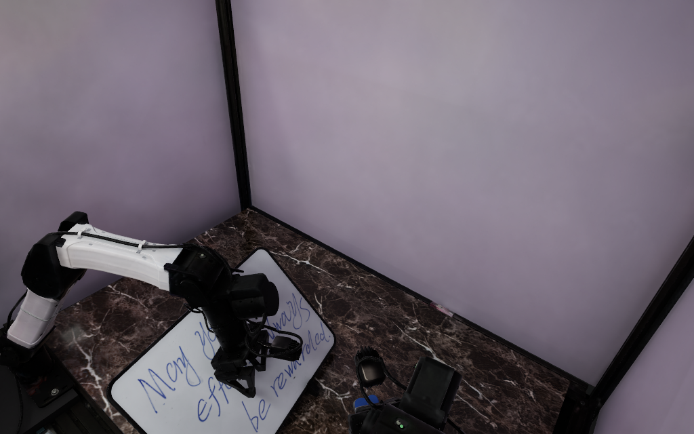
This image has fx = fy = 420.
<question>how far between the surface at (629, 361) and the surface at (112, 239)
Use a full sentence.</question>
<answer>The real-world distance between the surface at (629, 361) and the surface at (112, 239) is approximately 1021 mm.</answer>
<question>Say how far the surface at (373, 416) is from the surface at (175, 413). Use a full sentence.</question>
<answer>The estimated distance from the surface at (175, 413) to the surface at (373, 416) is 439 mm.</answer>
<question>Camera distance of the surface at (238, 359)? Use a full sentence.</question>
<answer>The surface at (238, 359) is at a depth of 709 mm.</answer>
